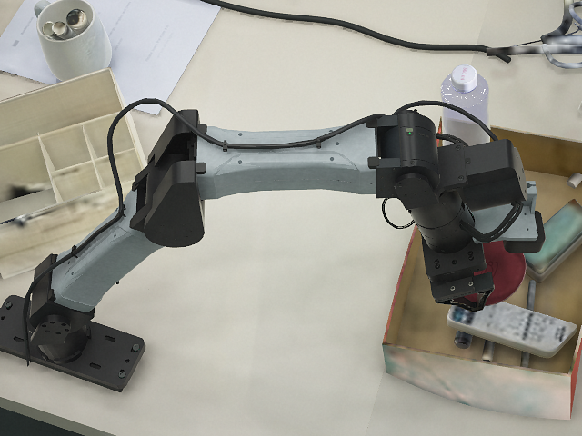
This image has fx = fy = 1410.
Which of the spot at (14, 198) or the spot at (550, 372) is the shorter distance from the camera?
Answer:
The spot at (550, 372) is nearer.
From the camera's point of view, is the white remote control at (508, 320) more than 250 centimeters away?
Answer:
No
How far does the camera sit from the spot at (543, 211)? Roughly is fine.
Answer:
Around 180 centimeters.
